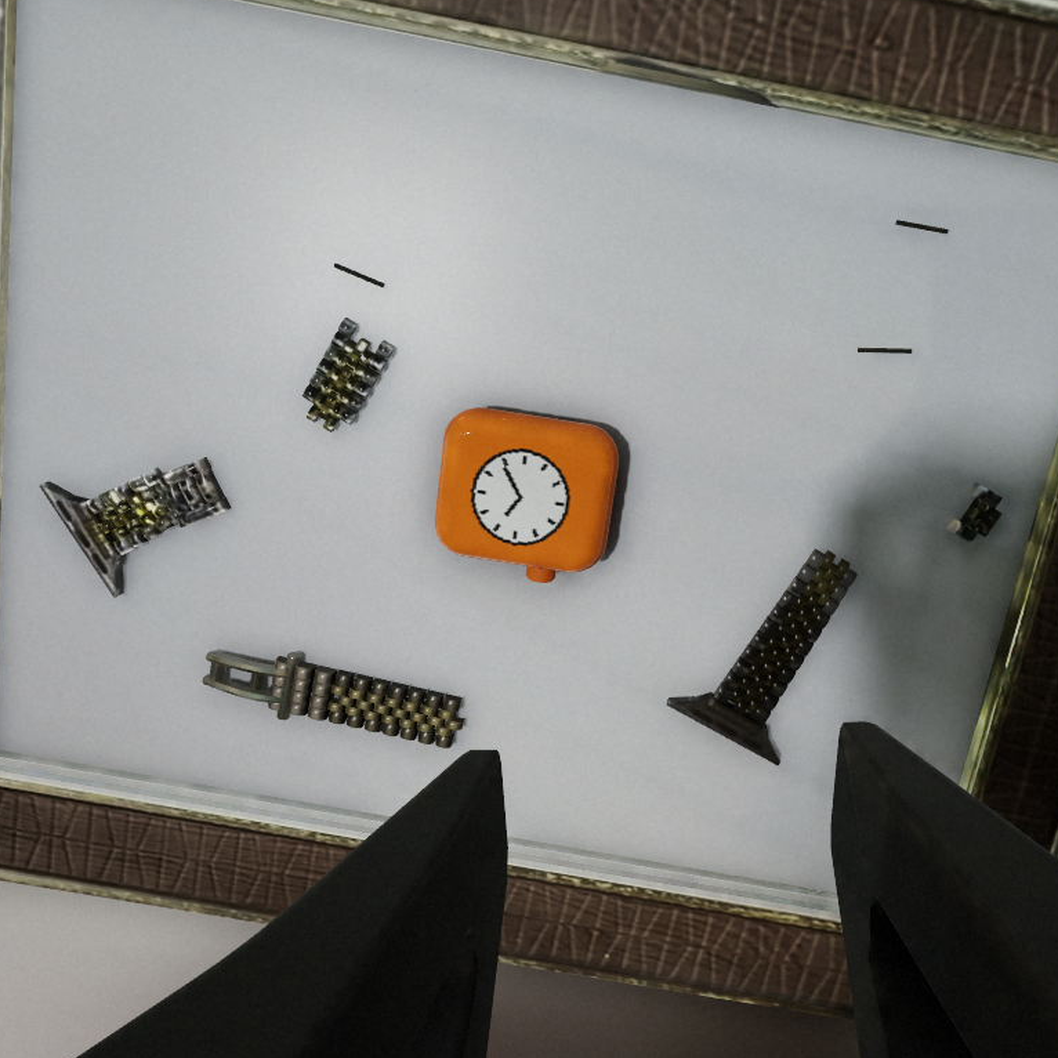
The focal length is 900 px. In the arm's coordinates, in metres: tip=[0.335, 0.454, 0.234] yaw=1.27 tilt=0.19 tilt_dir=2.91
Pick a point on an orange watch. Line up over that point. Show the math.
Orange watch: at (489, 484)
Where the gripper would land: (669, 481)
Offset right in the picture ≈ -0.040 m
Offset up in the picture ≈ 0.002 m
Picture right, in the arm's axes = (cos(yaw), sin(yaw)) = (cos(1.27), sin(1.27)) = (0.296, 0.955)
Picture up, in the arm's axes = (-sin(yaw), cos(yaw)) = (-0.955, 0.296)
Move = offset right × picture right + offset up × picture up = -0.040 × (0.296, 0.955) + 0.002 × (-0.955, 0.296) = (-0.014, -0.038) m
Target = tip + move = (0.335, 0.454) + (-0.014, -0.038) = (0.321, 0.416) m
Length of the move = √((-0.014)² + (-0.038)²) = 0.040 m
Lined up to begin with (within 0.02 m)? 0.040 ≥ 0.02, so no
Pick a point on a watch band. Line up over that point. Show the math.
Watch band: at (142, 504)
Where the gripper would land: (669, 481)
Offset right in the picture ≈ -0.126 m
Offset up in the picture ≈ -0.005 m
Picture right, in the arm's axes = (cos(yaw), sin(yaw)) = (cos(1.27), sin(1.27)) = (0.296, 0.955)
Picture up, in the arm's axes = (-sin(yaw), cos(yaw)) = (-0.955, 0.296)
Move = offset right × picture right + offset up × picture up = -0.126 × (0.296, 0.955) + (-0.005) × (-0.955, 0.296) = (-0.033, -0.122) m
Target = tip + move = (0.335, 0.454) + (-0.033, -0.122) = (0.302, 0.332) m
Length of the move = √((-0.033)² + (-0.122)²) = 0.126 m
Lined up to begin with (within 0.02 m)? 0.126 ≥ 0.02, so no
